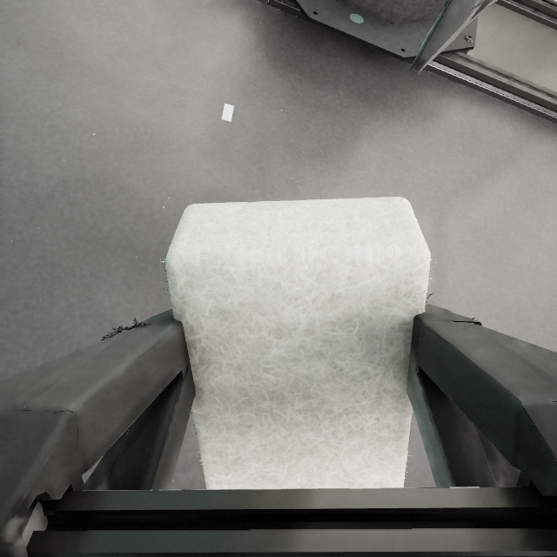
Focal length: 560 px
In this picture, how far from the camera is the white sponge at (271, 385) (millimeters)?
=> Around 139 millimetres.
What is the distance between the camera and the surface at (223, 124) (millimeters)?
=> Around 428 millimetres.
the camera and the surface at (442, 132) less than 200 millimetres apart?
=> No.
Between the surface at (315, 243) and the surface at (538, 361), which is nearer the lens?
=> The surface at (538, 361).
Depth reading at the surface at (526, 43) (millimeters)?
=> Around 618 millimetres.
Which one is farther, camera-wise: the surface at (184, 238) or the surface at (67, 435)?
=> The surface at (184, 238).
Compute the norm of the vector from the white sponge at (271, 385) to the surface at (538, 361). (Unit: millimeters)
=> Around 65 millimetres.
